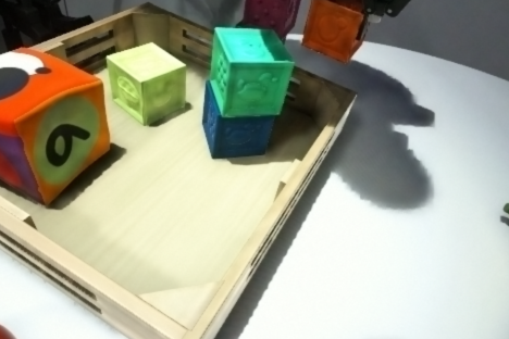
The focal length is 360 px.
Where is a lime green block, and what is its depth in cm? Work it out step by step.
Location: (132, 79)
Opposite edges: (138, 46), (160, 119)
Apparent size = sqrt((160 - 138)^2 + (119 - 46)^2) = 76 px
Physical size: about 7.5 cm
Distance from the camera = focal length * physical size / apparent size = 360 * 7.5 / 76 = 35.5 cm
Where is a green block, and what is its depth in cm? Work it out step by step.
Location: (263, 76)
Opposite edges: (250, 116), (253, 29)
Apparent size = sqrt((253 - 250)^2 + (116 - 29)^2) = 87 px
Physical size: about 7.5 cm
Distance from the camera = focal length * physical size / apparent size = 360 * 7.5 / 87 = 31.0 cm
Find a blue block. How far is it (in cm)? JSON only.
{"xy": [218, 134], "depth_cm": 32.3}
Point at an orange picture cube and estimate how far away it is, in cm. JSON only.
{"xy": [38, 114], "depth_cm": 23.5}
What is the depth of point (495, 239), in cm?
34.5
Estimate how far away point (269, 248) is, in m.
0.290
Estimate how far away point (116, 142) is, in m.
0.335
